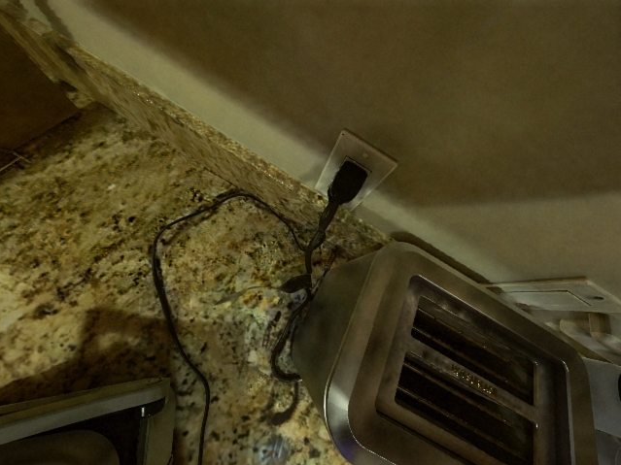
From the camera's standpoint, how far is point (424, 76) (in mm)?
135

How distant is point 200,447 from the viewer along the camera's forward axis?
250 millimetres

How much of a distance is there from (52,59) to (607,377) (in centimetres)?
88.4

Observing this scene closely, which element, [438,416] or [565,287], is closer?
[565,287]

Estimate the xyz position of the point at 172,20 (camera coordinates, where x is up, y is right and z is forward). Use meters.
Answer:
(0.209, -0.137, 0.189)

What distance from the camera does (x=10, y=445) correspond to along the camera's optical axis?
149mm

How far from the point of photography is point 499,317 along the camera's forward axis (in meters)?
0.196

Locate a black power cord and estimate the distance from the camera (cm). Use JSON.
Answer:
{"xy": [155, 242], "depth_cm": 29.7}

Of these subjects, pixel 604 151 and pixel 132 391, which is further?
pixel 132 391

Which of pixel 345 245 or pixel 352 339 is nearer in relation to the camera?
pixel 352 339

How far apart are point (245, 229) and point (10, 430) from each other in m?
0.287

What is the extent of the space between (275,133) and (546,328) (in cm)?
38.0

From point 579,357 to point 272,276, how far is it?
1.252 feet

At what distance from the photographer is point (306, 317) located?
1.005 ft

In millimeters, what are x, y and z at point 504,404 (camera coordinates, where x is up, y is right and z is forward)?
(-160, 180, 179)

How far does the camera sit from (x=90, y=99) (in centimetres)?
37.1

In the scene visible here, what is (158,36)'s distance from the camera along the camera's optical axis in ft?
0.693

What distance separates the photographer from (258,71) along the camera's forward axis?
0.190m
